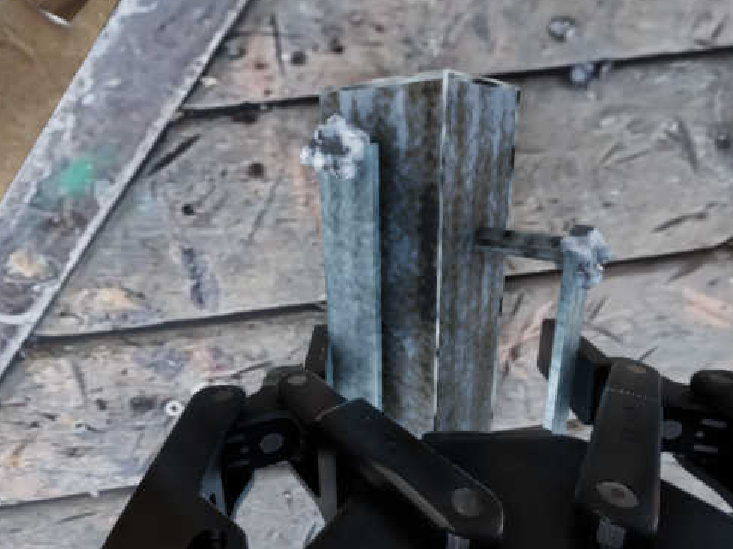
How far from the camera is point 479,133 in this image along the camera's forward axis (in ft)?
0.407

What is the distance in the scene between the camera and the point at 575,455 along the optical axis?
8.5cm

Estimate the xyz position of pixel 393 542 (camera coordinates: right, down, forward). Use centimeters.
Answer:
(0.4, 4.3, 6.7)

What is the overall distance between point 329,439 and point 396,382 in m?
0.057

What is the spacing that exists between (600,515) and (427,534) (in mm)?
27

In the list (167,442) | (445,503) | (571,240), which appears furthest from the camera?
(571,240)

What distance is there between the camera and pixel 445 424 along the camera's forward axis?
0.142 metres

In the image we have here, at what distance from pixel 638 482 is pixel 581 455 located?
17 mm

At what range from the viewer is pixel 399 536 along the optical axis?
0.068 meters

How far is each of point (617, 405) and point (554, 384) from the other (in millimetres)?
31

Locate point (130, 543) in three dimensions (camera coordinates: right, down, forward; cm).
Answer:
(-3.7, 4.2, 6.5)

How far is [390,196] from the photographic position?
4.95 inches

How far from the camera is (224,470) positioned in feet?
0.341

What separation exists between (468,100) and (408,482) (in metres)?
0.097

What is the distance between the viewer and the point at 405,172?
0.120m

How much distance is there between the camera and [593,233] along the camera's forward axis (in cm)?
11.1

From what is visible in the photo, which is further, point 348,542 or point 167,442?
point 167,442

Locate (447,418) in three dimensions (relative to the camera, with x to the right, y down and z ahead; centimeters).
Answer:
(2.8, 4.9, 14.2)

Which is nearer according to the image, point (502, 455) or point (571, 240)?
point (502, 455)

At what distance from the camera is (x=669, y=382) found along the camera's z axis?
0.115 metres

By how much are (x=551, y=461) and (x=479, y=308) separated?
0.068 m

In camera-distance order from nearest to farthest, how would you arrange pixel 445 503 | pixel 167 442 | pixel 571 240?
1. pixel 445 503
2. pixel 167 442
3. pixel 571 240
